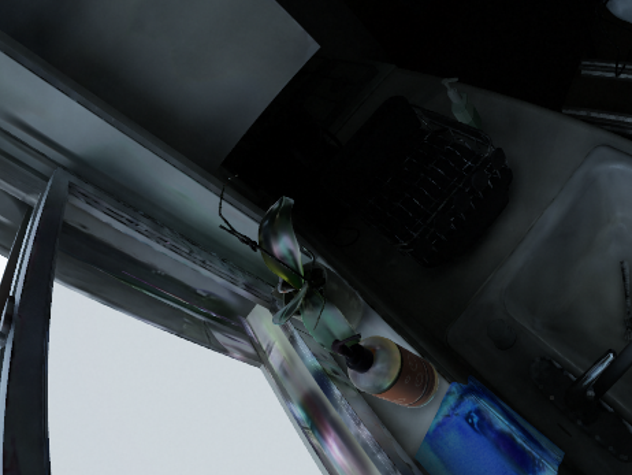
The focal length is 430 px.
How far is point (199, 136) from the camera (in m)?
0.67
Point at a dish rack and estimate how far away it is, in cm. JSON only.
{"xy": [426, 173], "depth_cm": 104.4}
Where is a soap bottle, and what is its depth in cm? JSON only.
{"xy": [390, 360], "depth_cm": 46.0}
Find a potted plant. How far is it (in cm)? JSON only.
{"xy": [334, 311], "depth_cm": 55.8}
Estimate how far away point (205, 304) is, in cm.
69.4
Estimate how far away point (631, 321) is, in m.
0.81
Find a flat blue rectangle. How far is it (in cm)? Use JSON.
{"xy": [509, 461], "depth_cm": 44.9}
